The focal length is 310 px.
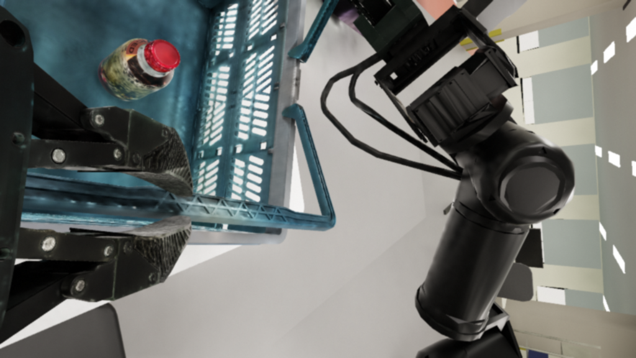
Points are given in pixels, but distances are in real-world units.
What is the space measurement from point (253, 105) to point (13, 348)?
78.8 centimetres

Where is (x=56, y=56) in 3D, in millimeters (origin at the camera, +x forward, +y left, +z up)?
(395, 339, 159)

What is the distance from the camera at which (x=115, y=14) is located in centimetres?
45.3

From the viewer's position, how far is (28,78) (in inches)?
2.73

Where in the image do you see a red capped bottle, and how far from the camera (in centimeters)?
(124, 78), 39.2 centimeters

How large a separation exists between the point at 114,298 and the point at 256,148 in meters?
0.336

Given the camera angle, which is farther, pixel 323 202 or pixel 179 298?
pixel 179 298

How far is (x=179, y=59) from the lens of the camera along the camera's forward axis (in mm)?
391

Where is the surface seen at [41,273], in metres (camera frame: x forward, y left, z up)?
(0.102, 0.092, -0.032)

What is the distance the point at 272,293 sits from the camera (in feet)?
5.721

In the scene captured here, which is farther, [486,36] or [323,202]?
[323,202]

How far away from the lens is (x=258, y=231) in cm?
41.1

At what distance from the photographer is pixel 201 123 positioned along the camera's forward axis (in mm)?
544

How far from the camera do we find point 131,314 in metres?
1.155

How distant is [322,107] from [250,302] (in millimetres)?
1483

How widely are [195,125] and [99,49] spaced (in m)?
0.168

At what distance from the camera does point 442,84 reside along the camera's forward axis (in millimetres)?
276

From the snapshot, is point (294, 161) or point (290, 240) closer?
point (294, 161)
